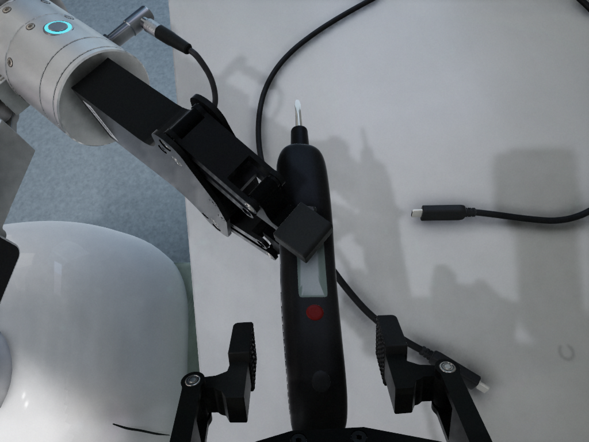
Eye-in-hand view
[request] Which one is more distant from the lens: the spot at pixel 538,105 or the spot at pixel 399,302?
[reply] The spot at pixel 538,105
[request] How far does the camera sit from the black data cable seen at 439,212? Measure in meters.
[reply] 0.303 m
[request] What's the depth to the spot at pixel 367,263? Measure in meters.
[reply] 0.307 m
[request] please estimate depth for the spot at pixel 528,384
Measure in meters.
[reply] 0.270 m
